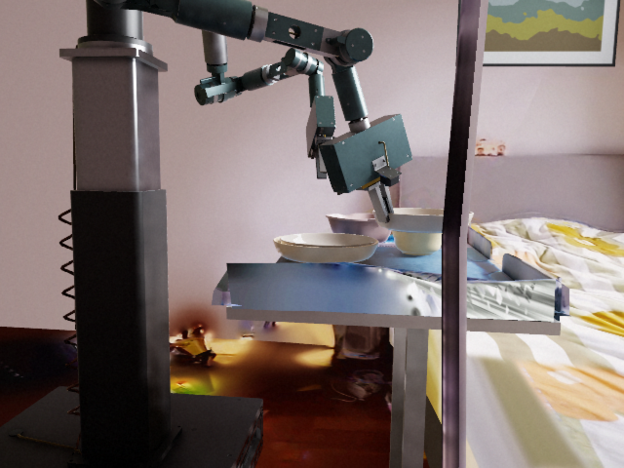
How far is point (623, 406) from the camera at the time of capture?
0.797 m

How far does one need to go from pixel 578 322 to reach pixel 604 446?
563mm

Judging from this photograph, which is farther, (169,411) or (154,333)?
(169,411)

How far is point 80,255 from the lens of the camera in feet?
3.192

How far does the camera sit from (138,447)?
3.304 ft

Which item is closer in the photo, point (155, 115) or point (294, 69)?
point (155, 115)

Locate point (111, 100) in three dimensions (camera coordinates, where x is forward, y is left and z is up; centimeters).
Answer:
(94.0, 36.3, 24.1)

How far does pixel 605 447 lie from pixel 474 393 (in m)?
0.200

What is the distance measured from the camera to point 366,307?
0.640m

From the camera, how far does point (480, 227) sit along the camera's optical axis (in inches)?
85.20

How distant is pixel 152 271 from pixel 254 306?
43.0 centimetres

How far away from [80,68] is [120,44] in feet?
0.283

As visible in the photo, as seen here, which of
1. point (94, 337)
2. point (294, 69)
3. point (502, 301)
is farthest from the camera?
point (294, 69)

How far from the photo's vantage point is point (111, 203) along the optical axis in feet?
3.129

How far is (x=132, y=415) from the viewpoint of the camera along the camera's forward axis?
3.283 feet

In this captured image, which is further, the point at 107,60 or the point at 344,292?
the point at 107,60

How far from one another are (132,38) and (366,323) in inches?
26.70

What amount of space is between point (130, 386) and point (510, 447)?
684 millimetres

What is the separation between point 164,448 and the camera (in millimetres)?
1068

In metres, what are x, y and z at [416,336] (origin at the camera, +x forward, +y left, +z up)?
(0.752, -0.152, -0.149)

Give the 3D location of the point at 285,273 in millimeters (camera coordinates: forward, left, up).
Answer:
(638, 33, -49)

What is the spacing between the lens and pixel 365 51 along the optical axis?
2.465 ft

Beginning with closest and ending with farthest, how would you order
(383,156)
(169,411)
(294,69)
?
(383,156), (169,411), (294,69)
